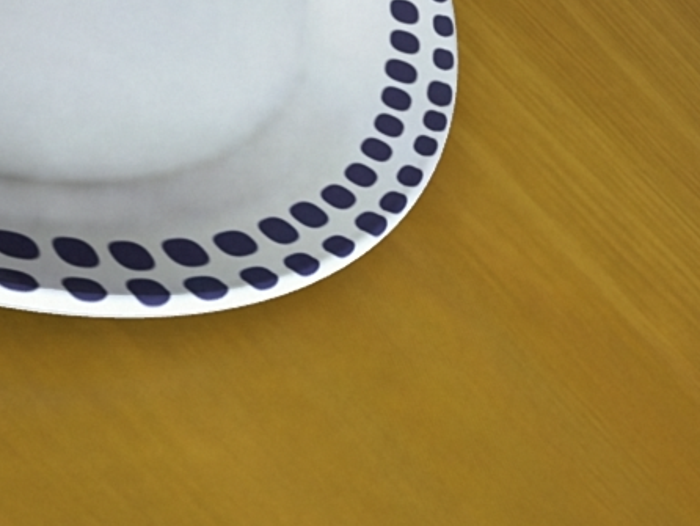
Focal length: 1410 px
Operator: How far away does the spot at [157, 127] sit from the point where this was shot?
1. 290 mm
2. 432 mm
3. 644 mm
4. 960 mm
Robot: 1
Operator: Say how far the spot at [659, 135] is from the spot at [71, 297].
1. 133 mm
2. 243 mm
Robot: 2
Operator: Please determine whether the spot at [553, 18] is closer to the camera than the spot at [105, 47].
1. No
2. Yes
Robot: 1
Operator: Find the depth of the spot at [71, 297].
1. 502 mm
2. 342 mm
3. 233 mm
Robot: 3
